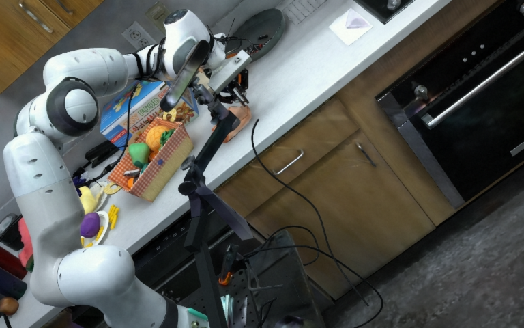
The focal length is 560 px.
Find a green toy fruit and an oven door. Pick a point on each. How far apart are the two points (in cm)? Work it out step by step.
Green toy fruit: pixel (140, 152), depth: about 178.0 cm
Oven door: pixel (478, 145), depth: about 180.4 cm
Gap across the image: about 108.5 cm
Depth gap = 180.4 - 178.0 = 2.4 cm
Distance = sqrt(gap across the image^2 + depth gap^2) = sqrt(108.5^2 + 2.4^2) = 108.5 cm
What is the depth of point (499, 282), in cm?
186.6
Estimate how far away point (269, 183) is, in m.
1.69
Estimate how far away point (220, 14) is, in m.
2.02
